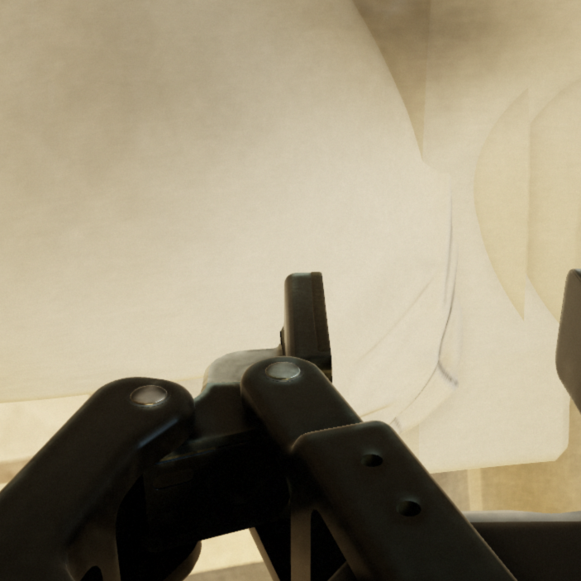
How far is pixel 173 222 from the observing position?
0.235m

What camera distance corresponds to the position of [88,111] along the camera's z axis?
0.729 feet

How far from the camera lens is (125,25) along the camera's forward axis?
22.1cm

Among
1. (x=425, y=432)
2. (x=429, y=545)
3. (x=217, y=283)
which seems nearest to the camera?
(x=429, y=545)

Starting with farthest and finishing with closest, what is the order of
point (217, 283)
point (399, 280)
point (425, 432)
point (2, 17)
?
1. point (425, 432)
2. point (399, 280)
3. point (217, 283)
4. point (2, 17)

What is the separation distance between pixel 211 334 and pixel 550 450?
5.25 inches

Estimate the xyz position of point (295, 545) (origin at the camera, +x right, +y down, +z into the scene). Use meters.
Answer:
(0.001, 0.031, 0.107)

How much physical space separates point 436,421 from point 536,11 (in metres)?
0.131

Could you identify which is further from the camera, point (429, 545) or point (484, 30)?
point (484, 30)

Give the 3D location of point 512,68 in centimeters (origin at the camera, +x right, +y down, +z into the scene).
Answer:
(6.3, -6.3, 25.7)

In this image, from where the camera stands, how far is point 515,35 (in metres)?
0.251

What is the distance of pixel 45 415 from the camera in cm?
31.2

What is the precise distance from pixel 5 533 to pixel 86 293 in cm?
14.5

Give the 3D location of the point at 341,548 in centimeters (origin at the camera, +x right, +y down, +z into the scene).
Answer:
(0.5, 2.6, 9.0)

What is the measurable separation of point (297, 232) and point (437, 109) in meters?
0.054

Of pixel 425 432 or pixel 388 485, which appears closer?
pixel 388 485

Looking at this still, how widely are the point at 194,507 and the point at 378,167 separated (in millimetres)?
160

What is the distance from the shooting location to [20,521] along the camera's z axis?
9.3 centimetres

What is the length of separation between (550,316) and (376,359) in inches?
2.47

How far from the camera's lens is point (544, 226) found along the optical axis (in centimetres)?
27.9

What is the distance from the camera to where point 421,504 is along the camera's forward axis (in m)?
0.088

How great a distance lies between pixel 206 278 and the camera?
24.2cm

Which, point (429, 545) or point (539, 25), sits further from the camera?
point (539, 25)
